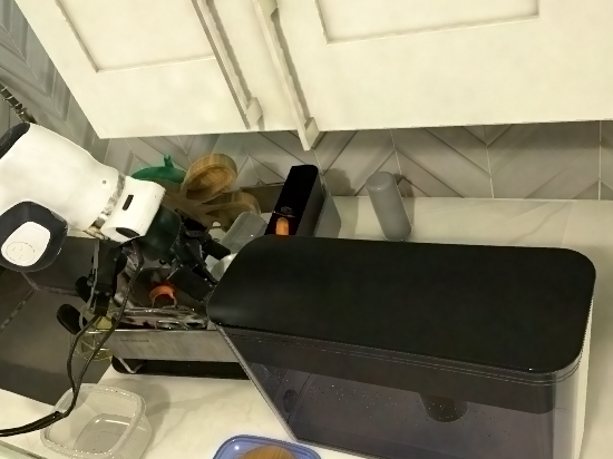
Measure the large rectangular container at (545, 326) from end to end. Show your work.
Actual size ≈ 36.3 cm
Opposite edges: (230, 263), (588, 317)
Size in the image = √((588 − 230)² + (317 − 263)²) = 362 px
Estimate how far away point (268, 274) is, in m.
0.681
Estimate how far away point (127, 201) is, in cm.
74.5
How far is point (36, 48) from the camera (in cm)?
123.6
